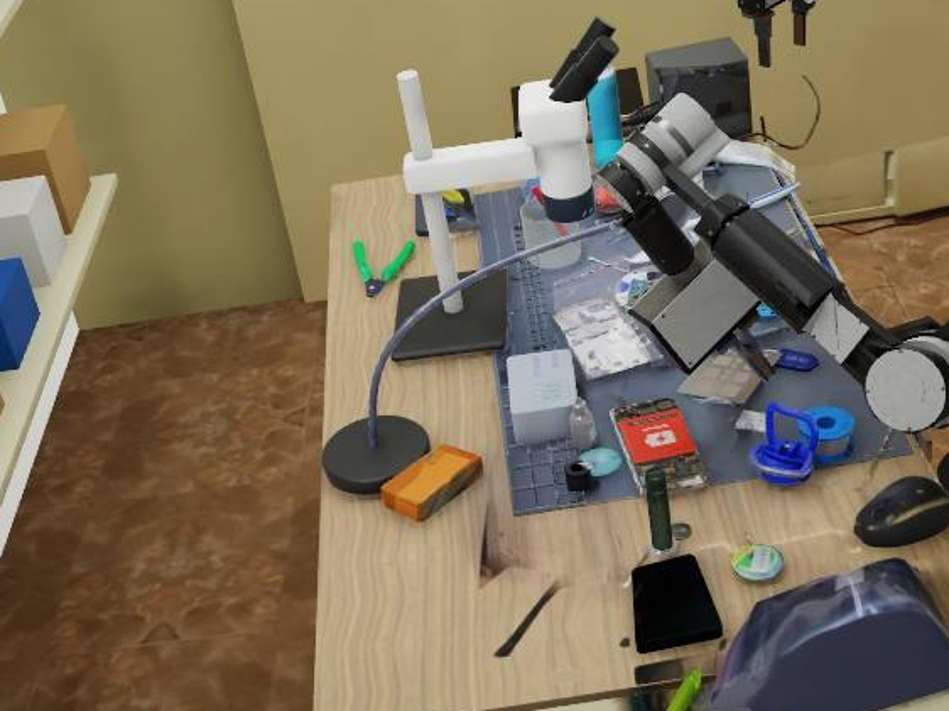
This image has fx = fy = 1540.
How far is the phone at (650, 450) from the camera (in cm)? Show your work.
Physical size ~ 7.5 cm
Endpoints: (626, 460), (690, 435)
Apparent size = sqrt((690 - 626)**2 + (460 - 435)**2) = 69 px
Depth = focal length * physical size / apparent size = 1540 * 7.5 / 69 = 167.4 cm
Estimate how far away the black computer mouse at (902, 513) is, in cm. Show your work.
Physical size ~ 9.4 cm
Endpoints: (857, 536), (947, 492)
Apparent size = sqrt((947 - 857)**2 + (536 - 492)**2) = 100 px
Depth = focal length * physical size / apparent size = 1540 * 9.4 / 100 = 144.8 cm
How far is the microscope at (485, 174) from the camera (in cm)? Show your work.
Physical size ~ 21.7 cm
Endpoints: (403, 173), (590, 176)
Apparent size = sqrt((590 - 403)**2 + (176 - 173)**2) = 187 px
Depth = focal length * physical size / apparent size = 1540 * 21.7 / 187 = 178.7 cm
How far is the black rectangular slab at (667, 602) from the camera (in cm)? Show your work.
Physical size ~ 7.3 cm
Endpoints: (633, 610), (710, 594)
Apparent size = sqrt((710 - 633)**2 + (610 - 594)**2) = 79 px
Depth = focal length * physical size / apparent size = 1540 * 7.3 / 79 = 142.3 cm
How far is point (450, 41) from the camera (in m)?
3.127
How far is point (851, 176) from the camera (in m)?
3.318
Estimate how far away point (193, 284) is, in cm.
342.0
